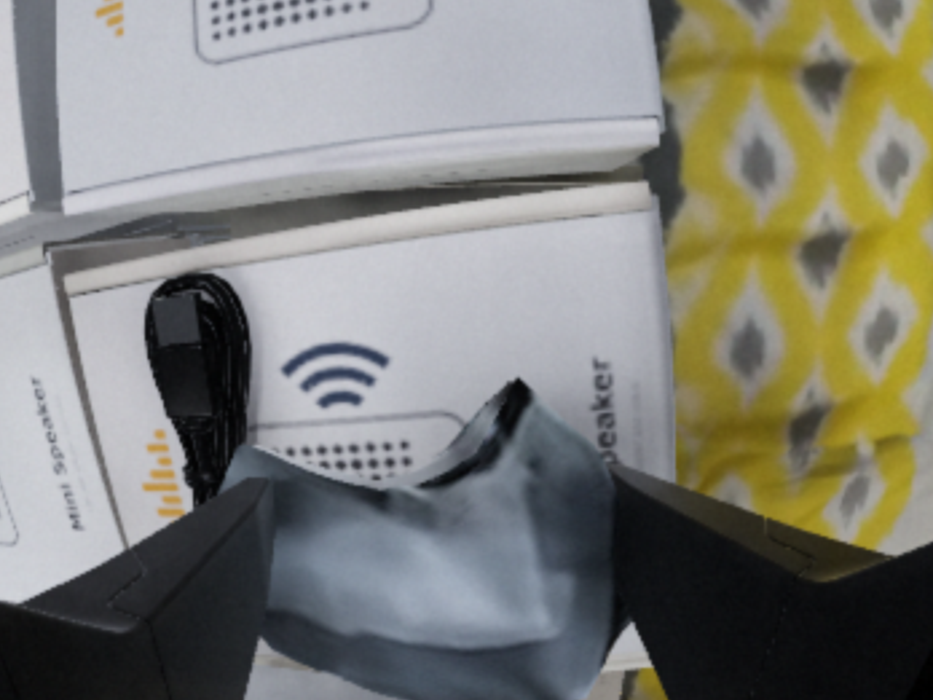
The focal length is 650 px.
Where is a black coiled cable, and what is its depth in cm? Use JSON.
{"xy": [186, 333], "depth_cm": 15.0}
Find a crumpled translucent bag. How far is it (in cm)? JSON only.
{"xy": [390, 567], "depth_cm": 10.4}
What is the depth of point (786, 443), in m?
0.289
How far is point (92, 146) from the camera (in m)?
0.160
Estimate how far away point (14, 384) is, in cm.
18.2
